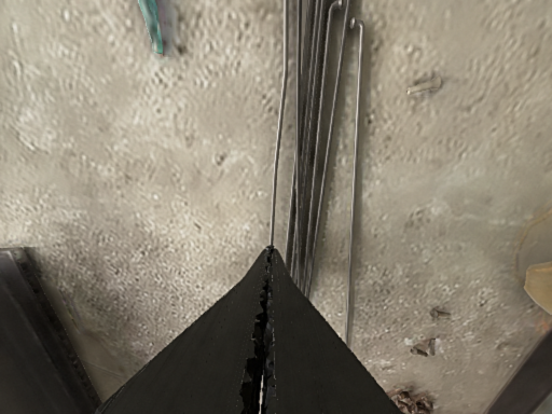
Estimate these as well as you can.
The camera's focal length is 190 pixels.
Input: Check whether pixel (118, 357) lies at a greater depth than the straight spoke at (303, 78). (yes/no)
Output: yes
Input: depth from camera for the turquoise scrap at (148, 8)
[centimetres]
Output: 7.6
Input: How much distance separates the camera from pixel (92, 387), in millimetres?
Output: 152
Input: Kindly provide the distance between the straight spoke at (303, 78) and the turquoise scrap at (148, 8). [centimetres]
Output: 6.9
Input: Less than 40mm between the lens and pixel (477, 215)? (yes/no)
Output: no
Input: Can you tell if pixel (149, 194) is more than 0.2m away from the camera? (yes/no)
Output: no
